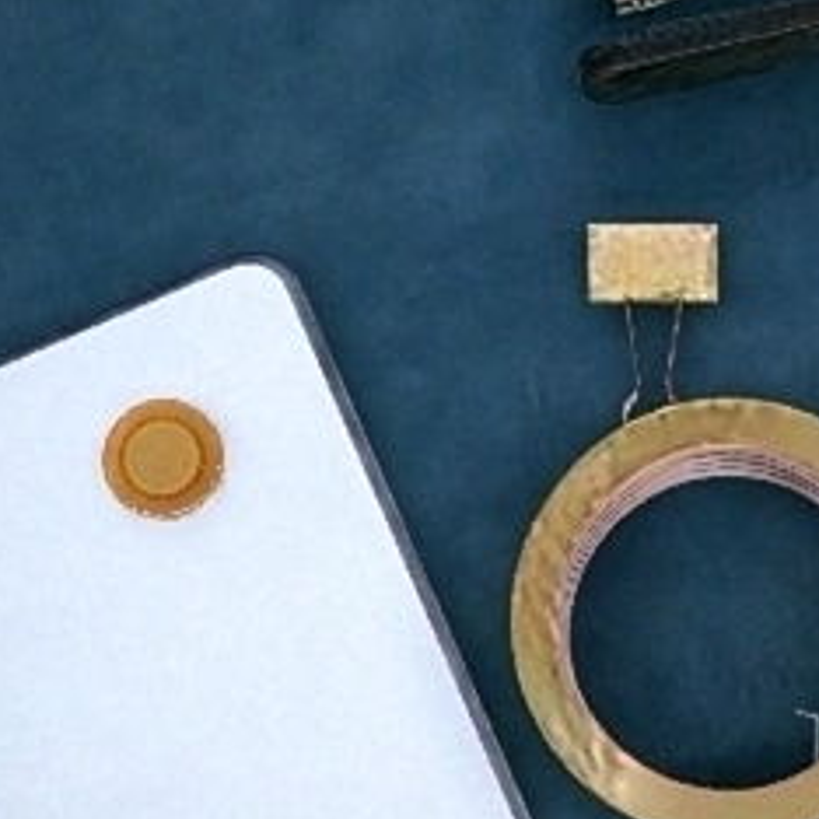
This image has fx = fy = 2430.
A grasp on the orange magnet requires a jaw opening of about 30 millimetres.
